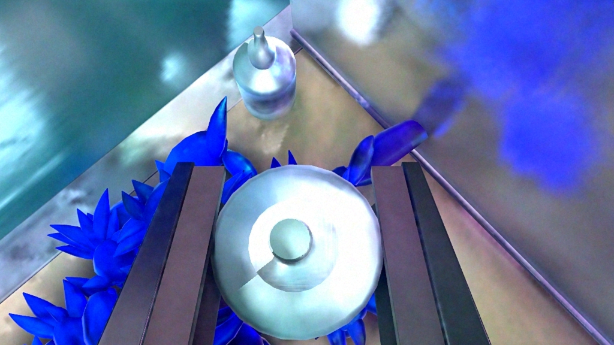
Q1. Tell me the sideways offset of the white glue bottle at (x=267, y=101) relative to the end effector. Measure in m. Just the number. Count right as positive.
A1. -0.021

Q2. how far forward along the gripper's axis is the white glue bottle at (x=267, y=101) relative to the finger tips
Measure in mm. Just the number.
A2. 142

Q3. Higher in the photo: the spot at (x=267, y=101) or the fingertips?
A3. the spot at (x=267, y=101)

